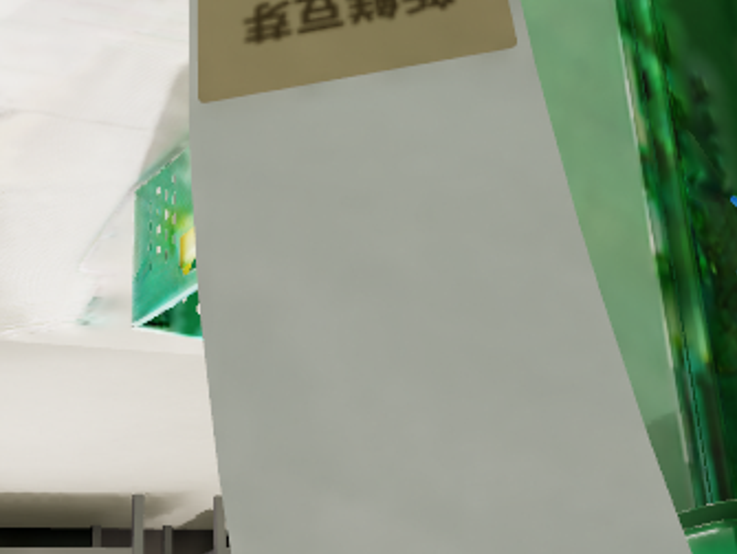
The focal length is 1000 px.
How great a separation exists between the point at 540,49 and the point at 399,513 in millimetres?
553

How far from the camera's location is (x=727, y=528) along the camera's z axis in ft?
1.18

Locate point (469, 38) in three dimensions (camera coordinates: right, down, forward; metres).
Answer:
(0.017, -0.040, 0.165)

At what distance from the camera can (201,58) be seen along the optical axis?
0.573 ft

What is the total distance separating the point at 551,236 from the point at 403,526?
46 millimetres

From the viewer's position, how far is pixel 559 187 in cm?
15.0

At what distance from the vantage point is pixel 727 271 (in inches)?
21.56

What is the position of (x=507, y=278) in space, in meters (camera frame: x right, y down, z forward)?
(0.020, 0.000, 0.146)

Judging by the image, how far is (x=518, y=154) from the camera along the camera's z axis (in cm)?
15.4

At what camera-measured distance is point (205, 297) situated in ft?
0.51

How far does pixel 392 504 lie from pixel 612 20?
512 mm

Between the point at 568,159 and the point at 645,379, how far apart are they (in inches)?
5.73

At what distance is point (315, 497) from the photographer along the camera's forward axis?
141 mm

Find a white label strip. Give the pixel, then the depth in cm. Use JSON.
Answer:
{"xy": [397, 260], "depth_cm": 15.1}

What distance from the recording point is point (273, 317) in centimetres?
15.2
